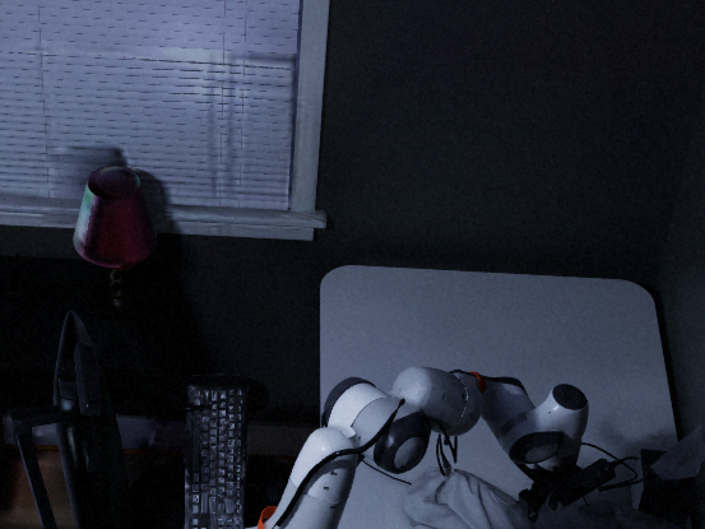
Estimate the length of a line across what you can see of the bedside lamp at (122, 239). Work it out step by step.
Physical size ≈ 17.8 cm
Opposite edges: (79, 253), (155, 230)
Size in pixels = sqrt((155 - 79)^2 + (253 - 230)^2) = 79 px
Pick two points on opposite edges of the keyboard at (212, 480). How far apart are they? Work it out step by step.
Physical size ≈ 14.1 cm
Opposite edges: (183, 480), (247, 481)
Size in pixels = sqrt((247 - 183)^2 + (481 - 480)^2) = 64 px
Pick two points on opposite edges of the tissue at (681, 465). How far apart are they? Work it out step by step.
Physical size ≈ 10.6 cm
Opposite edges: (664, 479), (704, 448)
Size in pixels = sqrt((704 - 664)^2 + (479 - 448)^2) = 51 px
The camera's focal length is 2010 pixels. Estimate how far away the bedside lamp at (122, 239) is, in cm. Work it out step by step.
Distance from the camera = focal length * physical size / size in pixels = 2010 * 17.8 / 79 = 452.9 cm
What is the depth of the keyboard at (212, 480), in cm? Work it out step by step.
Distance from the camera = focal length * physical size / size in pixels = 2010 * 14.1 / 64 = 442.8 cm
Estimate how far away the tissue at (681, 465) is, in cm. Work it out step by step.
Distance from the camera = focal length * physical size / size in pixels = 2010 * 10.6 / 51 = 417.8 cm
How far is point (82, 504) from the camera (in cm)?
397.5
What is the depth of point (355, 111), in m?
4.51
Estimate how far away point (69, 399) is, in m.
3.91
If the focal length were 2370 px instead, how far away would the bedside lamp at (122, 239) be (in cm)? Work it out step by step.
Distance from the camera = focal length * physical size / size in pixels = 2370 * 17.8 / 79 = 534.0 cm
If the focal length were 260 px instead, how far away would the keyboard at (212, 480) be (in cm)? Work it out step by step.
Distance from the camera = focal length * physical size / size in pixels = 260 * 14.1 / 64 = 57.3 cm
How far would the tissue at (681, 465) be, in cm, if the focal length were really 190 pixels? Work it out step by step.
Distance from the camera = focal length * physical size / size in pixels = 190 * 10.6 / 51 = 39.5 cm
